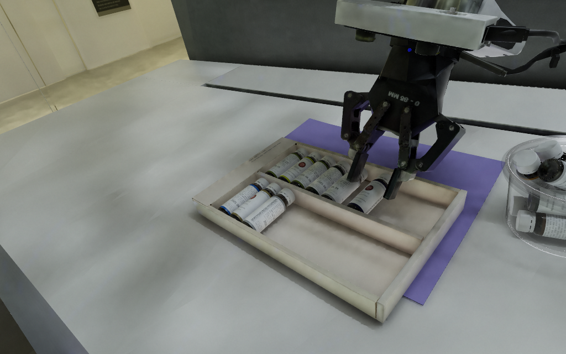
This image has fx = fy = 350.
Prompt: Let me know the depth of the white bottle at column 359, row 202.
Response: Somewhere near 41.0 cm.

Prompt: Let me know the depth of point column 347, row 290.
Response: Somewhere near 31.9 cm.

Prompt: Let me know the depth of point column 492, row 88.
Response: Somewhere near 65.2 cm.

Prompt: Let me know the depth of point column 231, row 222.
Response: Somewhere near 42.0 cm.

